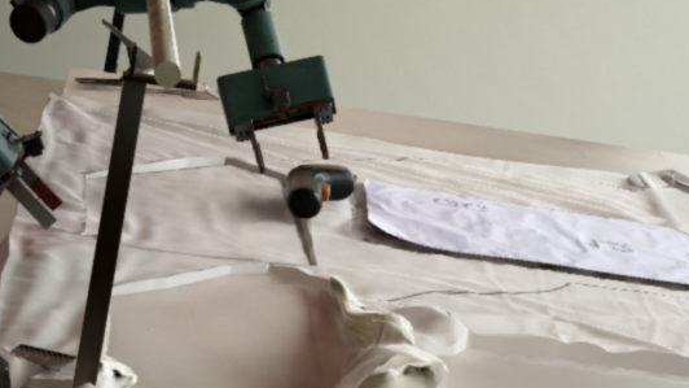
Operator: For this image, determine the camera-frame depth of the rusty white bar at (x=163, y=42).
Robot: 271 cm
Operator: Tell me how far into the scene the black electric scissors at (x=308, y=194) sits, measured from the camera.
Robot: 361 cm
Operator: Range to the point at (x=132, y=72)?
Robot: 264 cm
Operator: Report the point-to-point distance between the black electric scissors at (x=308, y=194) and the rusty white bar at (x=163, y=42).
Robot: 92 cm
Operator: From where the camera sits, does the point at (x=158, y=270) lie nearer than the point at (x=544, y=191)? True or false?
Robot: true
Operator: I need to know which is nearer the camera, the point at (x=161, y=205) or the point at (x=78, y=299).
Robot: the point at (x=78, y=299)
